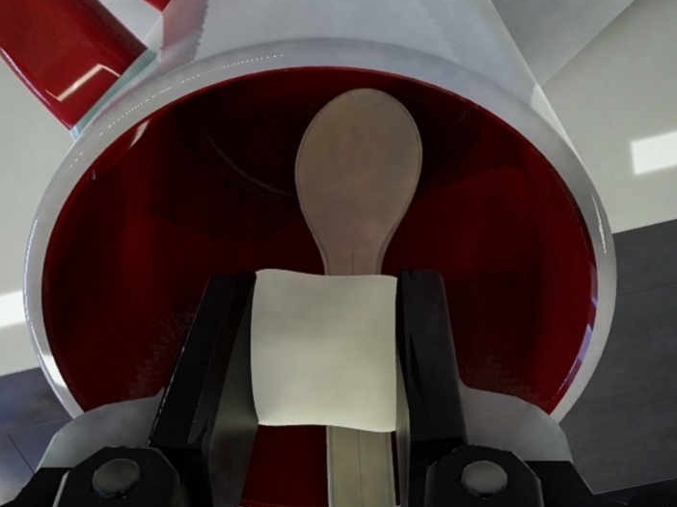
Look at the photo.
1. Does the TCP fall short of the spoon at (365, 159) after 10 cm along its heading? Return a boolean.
False
